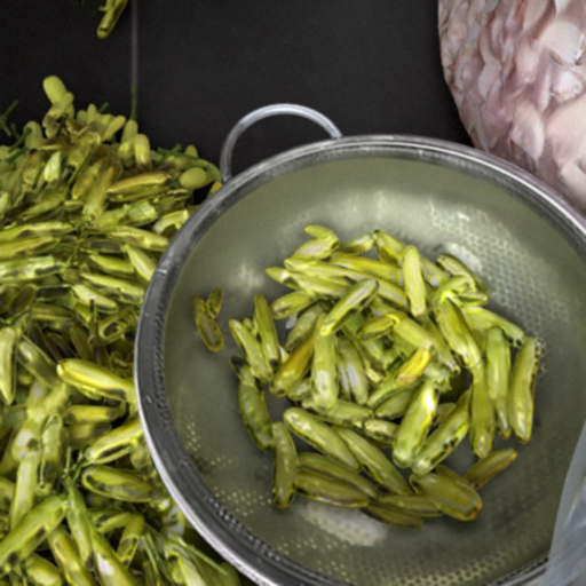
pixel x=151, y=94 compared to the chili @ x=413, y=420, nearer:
the chili @ x=413, y=420
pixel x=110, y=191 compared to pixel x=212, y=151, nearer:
pixel x=110, y=191
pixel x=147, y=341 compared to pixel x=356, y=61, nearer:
pixel x=147, y=341
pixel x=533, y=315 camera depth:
40.8 cm
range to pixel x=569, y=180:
39.1 cm
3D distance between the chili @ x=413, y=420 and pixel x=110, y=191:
21.3 cm
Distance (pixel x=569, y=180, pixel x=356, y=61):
20.1 cm
